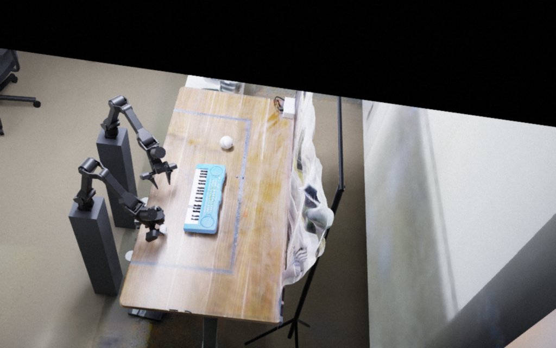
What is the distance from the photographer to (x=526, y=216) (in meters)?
1.747

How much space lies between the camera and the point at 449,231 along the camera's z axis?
2.353 m

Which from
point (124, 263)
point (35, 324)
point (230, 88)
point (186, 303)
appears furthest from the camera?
point (230, 88)

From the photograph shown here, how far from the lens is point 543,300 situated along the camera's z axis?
157.9 centimetres

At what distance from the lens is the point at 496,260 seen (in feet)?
6.231

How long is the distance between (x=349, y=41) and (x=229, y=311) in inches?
63.28

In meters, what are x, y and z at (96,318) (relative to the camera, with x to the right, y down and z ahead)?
(-1.108, 0.883, 3.190)

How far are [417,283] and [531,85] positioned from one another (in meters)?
1.698

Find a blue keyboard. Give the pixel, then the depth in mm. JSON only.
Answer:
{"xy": [211, 182], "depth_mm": 2793}

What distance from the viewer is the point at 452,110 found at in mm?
1110

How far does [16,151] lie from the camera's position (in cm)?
391.1

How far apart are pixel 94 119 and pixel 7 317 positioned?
1.684 m

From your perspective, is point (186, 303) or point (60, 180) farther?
point (60, 180)

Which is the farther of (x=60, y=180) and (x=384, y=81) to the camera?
(x=60, y=180)

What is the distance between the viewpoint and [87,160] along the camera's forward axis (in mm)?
2348

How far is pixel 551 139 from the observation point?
5.482 ft

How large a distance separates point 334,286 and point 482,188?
5.382ft

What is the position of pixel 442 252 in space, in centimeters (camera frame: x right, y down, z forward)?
(75.2, 35.7, 239.4)

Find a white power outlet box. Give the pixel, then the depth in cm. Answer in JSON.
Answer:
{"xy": [291, 105], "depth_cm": 323.9}
